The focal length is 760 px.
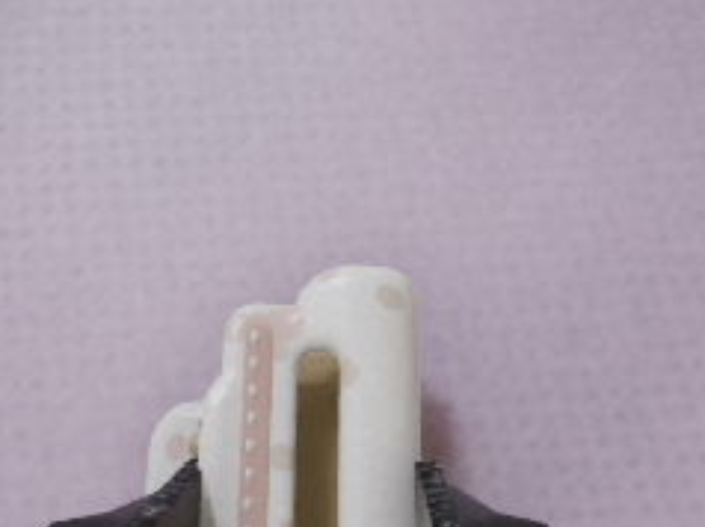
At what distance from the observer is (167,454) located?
0.14 metres

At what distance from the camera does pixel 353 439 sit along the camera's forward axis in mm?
116

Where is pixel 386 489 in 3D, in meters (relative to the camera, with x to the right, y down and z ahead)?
(0.005, 0.035, 0.115)

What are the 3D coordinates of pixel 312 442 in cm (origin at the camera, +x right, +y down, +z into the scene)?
(-0.7, 3.3, 13.5)

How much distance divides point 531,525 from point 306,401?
0.06m

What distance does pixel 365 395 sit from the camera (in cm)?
11.8

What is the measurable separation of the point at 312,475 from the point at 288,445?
0.063 feet

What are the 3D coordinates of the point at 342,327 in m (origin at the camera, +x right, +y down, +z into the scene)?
(-0.002, 0.011, 0.120)

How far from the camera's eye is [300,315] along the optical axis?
0.12 meters

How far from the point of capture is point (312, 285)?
0.12 meters

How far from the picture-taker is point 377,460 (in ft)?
0.38

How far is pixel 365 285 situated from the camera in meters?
0.12

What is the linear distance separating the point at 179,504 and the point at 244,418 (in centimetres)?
2.0

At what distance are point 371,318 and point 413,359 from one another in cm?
1.0

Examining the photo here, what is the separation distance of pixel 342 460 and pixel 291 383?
1.4 cm

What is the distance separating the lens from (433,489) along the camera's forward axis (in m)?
0.10

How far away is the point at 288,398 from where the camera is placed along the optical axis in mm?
119
